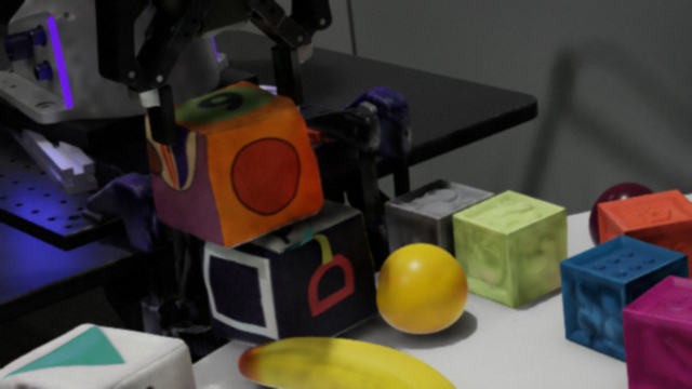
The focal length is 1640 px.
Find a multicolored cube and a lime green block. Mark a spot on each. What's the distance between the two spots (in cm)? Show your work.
Multicolored cube: pixel (227, 183), depth ~ 98.1 cm
Lime green block: pixel (521, 251), depth ~ 105.9 cm
Difference across the image ~ 18.9 cm
Depth difference = 105.9 - 98.1 = 7.8 cm
Total distance = sqrt(difference across the image**2 + depth difference**2) = sqrt(18.9**2 + 7.8**2) = 20.4 cm
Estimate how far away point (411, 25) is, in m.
2.592
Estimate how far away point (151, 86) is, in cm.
96.6
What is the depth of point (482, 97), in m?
1.438
